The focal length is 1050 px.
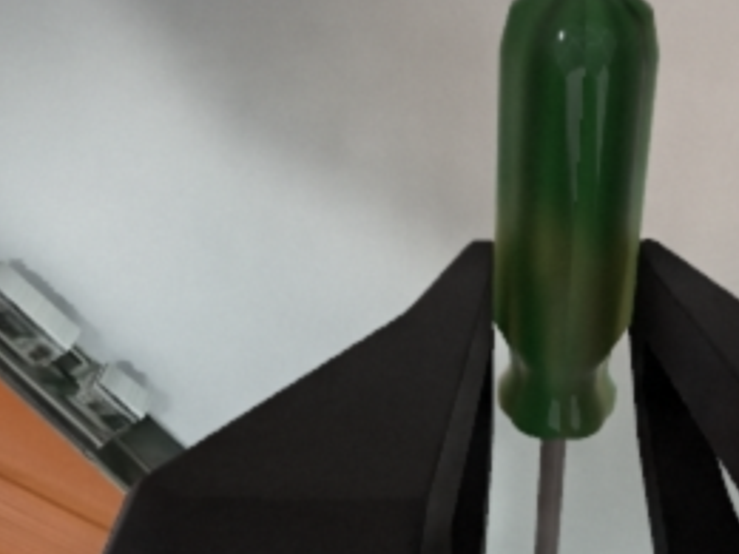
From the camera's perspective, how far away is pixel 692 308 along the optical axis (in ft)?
0.33

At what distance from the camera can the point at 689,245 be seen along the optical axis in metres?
0.20

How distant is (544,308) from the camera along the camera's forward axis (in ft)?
0.42

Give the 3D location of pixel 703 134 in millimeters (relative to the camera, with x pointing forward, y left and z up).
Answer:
(183, -61, 26)

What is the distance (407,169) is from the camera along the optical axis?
0.19 metres

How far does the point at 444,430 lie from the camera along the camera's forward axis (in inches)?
2.97

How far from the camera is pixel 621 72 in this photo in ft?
0.36

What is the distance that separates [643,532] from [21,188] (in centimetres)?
15.3

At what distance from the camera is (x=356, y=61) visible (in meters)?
0.18

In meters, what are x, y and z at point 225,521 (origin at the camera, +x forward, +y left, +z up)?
(0.065, 0.008, -0.014)

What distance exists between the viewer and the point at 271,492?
67 millimetres
